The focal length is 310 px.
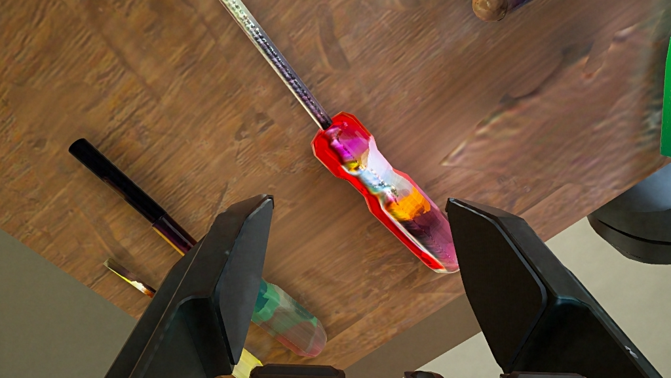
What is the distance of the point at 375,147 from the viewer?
0.14 meters

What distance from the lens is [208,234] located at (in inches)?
2.84

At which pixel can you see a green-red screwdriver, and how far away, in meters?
(290,329), 0.174 meters

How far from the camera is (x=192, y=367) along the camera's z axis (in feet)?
0.20

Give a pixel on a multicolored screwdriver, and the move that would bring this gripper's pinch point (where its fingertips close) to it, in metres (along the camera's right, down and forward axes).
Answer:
[418,221], offset (0.029, 0.011, 0.033)

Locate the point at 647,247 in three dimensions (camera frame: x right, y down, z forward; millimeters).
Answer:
(271, 50, 266)

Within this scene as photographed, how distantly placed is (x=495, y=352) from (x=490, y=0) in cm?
11.1

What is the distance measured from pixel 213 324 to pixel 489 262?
0.221ft

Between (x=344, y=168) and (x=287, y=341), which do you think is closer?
(x=344, y=168)

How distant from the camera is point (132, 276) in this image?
0.575ft

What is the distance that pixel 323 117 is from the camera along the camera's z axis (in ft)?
0.42

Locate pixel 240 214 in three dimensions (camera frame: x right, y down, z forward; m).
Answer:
(-0.025, 0.007, 0.080)

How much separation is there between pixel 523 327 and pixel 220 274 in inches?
2.54

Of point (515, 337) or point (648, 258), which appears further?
point (648, 258)

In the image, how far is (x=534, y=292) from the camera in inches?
2.44

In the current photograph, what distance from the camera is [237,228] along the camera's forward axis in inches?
2.92

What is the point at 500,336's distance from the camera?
2.88 inches

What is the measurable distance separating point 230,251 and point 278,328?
0.12 metres

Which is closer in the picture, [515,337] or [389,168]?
[515,337]

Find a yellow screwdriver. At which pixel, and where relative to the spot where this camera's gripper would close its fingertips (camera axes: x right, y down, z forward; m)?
(137, 281), offset (-0.124, 0.048, 0.065)
